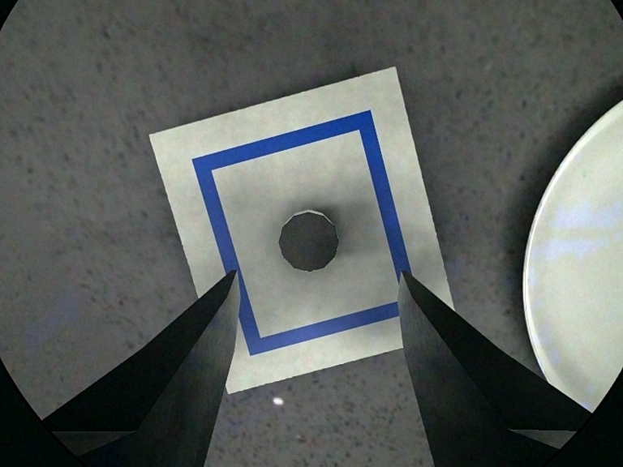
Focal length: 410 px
- pixel (442,453) distance to camera: 0.088 m
- camera-to-pixel (55,131) distance: 0.197 m
- pixel (188,71)/pixel (295,167) closer to camera: pixel (295,167)
- pixel (52,153) depth: 0.198 m
- pixel (96,276) camera depth: 0.204 m
- pixel (100,71) range from camera: 0.195 m
- direct distance pixel (442,453)–pixel (96,276): 0.179 m
